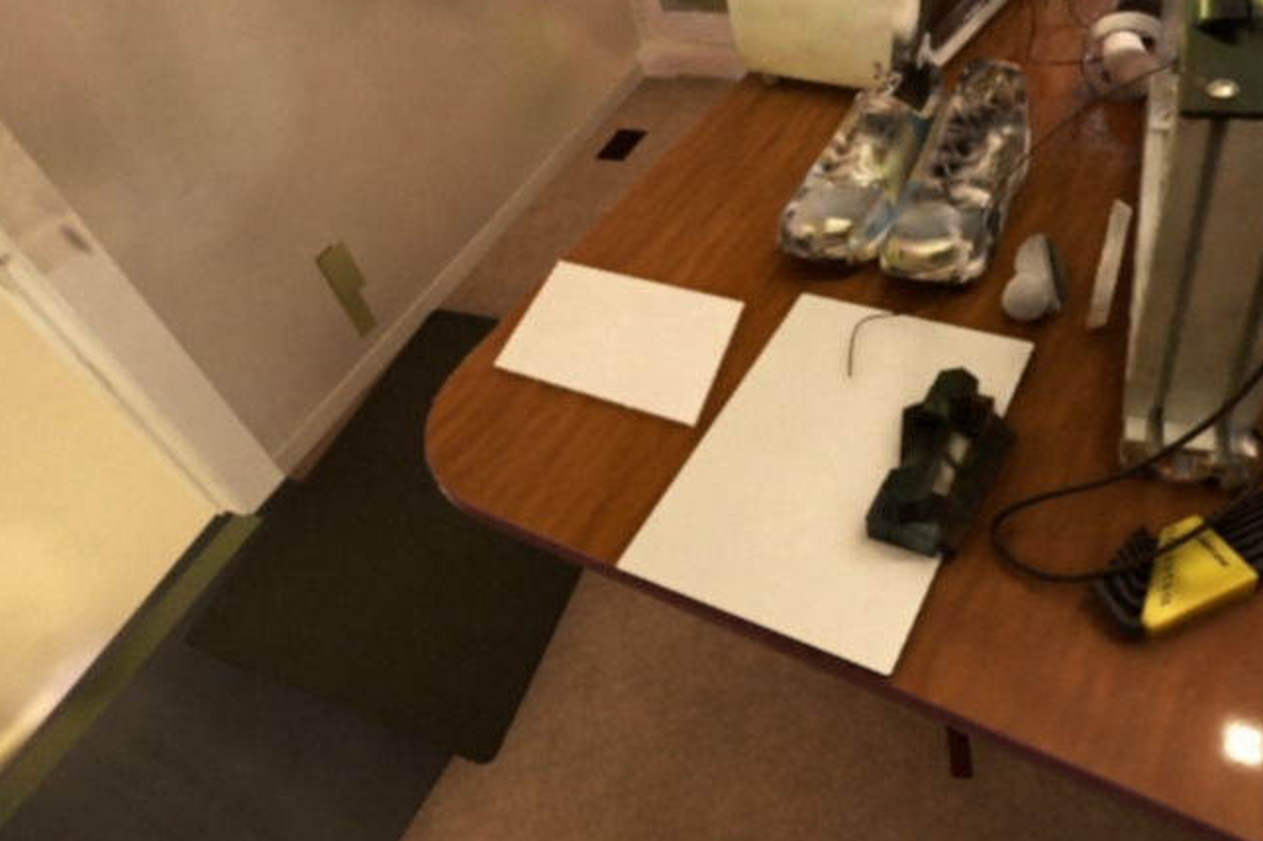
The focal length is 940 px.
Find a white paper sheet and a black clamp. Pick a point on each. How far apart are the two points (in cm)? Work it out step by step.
White paper sheet: at (569, 320), depth ≈ 85.8 cm
Black clamp: at (944, 487), depth ≈ 63.2 cm
Difference in the image plane ≈ 31.8 cm
Depth difference = 85.8 - 63.2 = 22.6 cm
Straight-line distance = sqrt(difference in the image plane^2 + depth difference^2) = sqrt(31.8^2 + 22.6^2) = 39.0 cm
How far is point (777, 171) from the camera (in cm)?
98.1
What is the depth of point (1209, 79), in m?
0.486
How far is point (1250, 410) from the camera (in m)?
0.590
